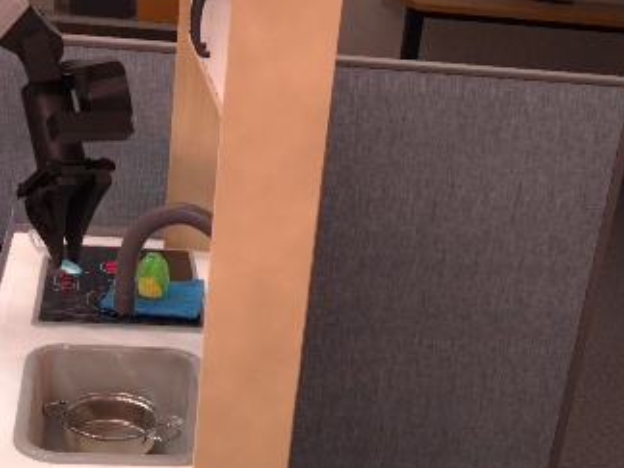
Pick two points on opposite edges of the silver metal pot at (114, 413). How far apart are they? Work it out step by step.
Real size ≈ 11.1 cm
Edges: (61, 423), (172, 423)
Size in the image = 172 - 61 = 111 px
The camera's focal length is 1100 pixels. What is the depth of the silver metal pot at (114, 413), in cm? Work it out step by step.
Depth = focal length × real size / size in the image = 1100 × 11.1 / 111 = 110.0 cm
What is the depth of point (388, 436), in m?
1.780
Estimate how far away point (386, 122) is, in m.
1.582
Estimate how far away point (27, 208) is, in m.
1.271
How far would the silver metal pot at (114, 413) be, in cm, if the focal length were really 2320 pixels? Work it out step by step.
Depth = focal length × real size / size in the image = 2320 × 11.1 / 111 = 232.0 cm
